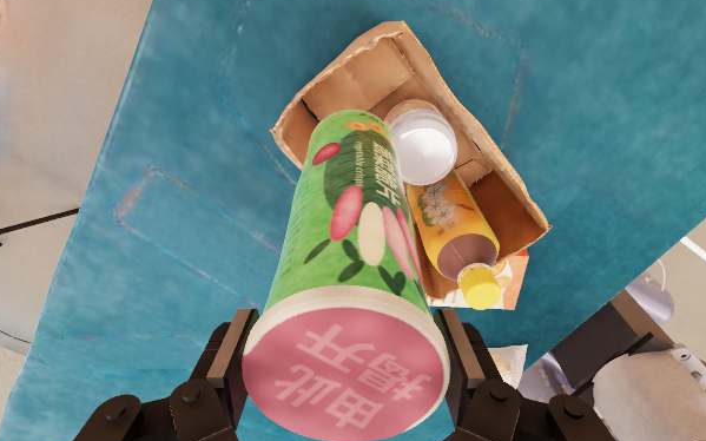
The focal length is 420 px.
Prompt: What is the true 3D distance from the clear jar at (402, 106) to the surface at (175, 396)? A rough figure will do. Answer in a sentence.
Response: The clear jar at (402, 106) and the surface at (175, 396) are 0.38 m apart.

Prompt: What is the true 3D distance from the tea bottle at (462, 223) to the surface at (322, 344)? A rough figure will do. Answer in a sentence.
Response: The tea bottle at (462, 223) and the surface at (322, 344) are 0.27 m apart.

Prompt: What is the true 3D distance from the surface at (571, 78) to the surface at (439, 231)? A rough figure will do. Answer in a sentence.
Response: The surface at (571, 78) and the surface at (439, 231) are 0.24 m apart.

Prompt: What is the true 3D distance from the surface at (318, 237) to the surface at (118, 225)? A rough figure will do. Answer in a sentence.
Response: The surface at (318, 237) and the surface at (118, 225) are 0.49 m apart.

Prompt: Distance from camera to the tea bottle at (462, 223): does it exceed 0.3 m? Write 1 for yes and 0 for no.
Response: 1

